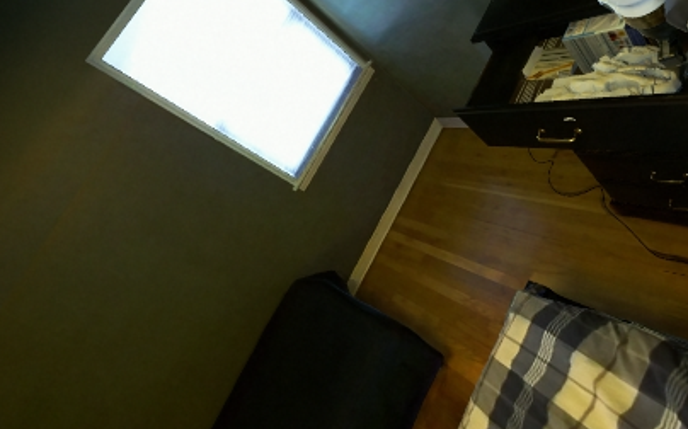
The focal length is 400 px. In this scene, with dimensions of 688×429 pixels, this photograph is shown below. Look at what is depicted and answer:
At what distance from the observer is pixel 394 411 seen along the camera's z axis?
1891 millimetres

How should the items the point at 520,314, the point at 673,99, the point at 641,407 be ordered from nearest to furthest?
the point at 673,99 < the point at 641,407 < the point at 520,314

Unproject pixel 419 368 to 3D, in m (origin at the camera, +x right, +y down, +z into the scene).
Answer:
(0.379, 0.720, 1.899)

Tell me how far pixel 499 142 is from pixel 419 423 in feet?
5.223

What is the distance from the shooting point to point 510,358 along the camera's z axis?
1.203 m

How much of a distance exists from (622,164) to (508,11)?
724 mm

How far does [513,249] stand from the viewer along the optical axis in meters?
2.065

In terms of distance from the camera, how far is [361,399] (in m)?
1.828

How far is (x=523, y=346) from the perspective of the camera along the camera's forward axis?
1191mm

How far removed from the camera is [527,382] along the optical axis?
1134 millimetres

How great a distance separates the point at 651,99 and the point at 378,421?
172.0 centimetres

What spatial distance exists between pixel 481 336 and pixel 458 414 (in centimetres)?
37.6

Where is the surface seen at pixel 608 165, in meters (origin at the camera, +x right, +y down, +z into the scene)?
(1.005, -0.184, 1.371)

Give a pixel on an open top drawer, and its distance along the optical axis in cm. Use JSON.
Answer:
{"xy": [668, 130], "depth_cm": 68.8}

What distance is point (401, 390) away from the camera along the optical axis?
1.903m

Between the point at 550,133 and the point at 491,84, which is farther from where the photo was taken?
the point at 491,84

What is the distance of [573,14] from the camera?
2.781 feet
